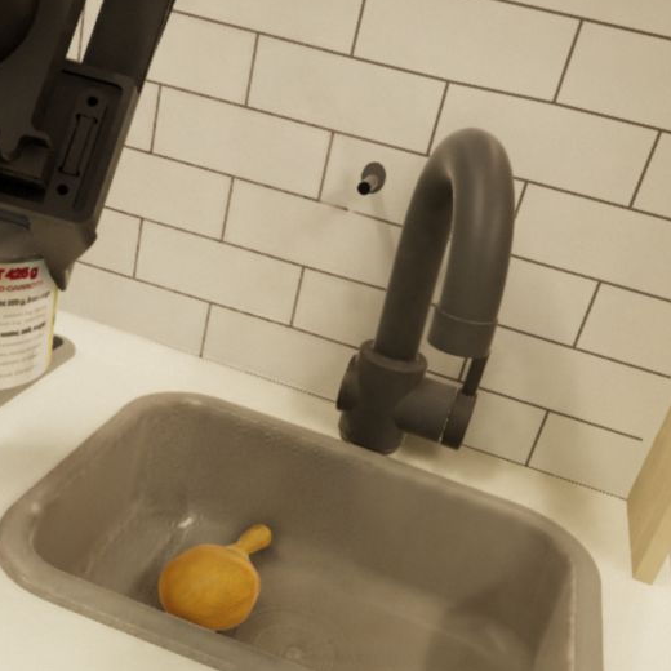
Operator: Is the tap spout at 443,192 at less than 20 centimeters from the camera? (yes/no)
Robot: No
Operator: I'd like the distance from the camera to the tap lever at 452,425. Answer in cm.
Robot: 44.9 centimeters
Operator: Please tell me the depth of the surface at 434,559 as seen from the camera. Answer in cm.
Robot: 45.3 centimeters
